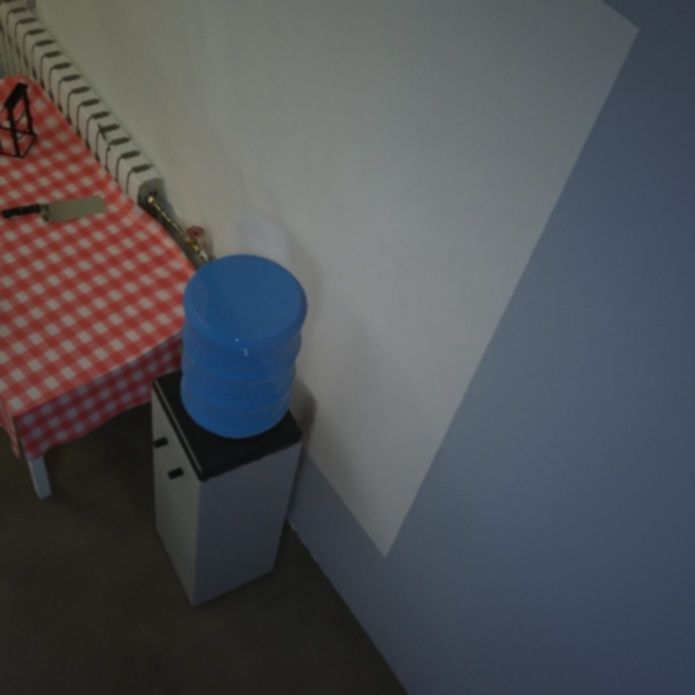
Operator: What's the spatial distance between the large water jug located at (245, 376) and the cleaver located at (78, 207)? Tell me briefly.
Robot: approx 1.13 metres
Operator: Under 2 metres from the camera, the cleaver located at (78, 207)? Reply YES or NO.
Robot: NO
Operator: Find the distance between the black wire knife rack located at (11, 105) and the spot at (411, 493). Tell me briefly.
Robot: approx 1.68 metres
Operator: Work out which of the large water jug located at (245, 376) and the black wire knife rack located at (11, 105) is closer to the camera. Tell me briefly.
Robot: Pretty sure it's the large water jug.
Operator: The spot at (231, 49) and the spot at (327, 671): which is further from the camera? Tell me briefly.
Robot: The spot at (327, 671), by depth.
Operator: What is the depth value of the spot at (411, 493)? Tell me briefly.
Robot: 2.10 metres or so.
